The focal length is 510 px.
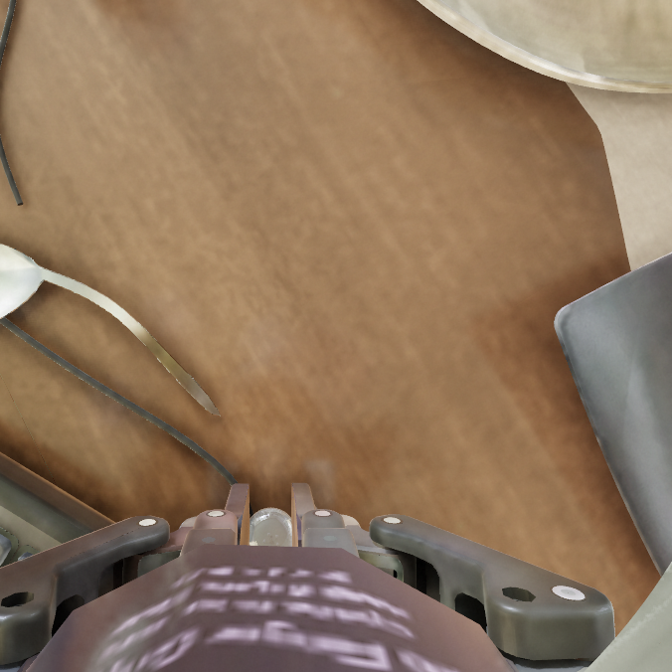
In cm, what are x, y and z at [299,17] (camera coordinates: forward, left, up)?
(20.1, 1.5, 13.5)

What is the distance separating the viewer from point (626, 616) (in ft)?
0.705

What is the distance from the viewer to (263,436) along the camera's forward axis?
0.198 metres

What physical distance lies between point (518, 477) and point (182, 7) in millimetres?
231

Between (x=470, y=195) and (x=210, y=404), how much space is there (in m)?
0.131

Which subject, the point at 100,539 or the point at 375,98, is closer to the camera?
the point at 100,539

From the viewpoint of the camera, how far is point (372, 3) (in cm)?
20.5

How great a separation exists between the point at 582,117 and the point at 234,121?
5.64 inches

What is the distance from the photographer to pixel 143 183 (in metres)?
0.193

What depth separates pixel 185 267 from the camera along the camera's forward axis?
195 mm

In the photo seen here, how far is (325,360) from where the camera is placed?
202 millimetres

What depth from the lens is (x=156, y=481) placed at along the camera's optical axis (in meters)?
0.193

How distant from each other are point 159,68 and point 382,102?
94mm

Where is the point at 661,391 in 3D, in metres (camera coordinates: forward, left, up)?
(0.193, -0.108, -0.017)

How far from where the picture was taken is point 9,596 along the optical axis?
99mm

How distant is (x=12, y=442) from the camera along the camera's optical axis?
186mm

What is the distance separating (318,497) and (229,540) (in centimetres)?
8.3

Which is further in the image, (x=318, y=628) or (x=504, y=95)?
(x=504, y=95)

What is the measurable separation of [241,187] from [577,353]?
132 mm

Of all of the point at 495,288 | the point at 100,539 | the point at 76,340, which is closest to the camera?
the point at 100,539

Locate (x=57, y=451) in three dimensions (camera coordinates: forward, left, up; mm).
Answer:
(188, 105, -43)

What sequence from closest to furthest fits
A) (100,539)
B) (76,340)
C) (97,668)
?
(97,668)
(100,539)
(76,340)

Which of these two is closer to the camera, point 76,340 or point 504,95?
point 76,340
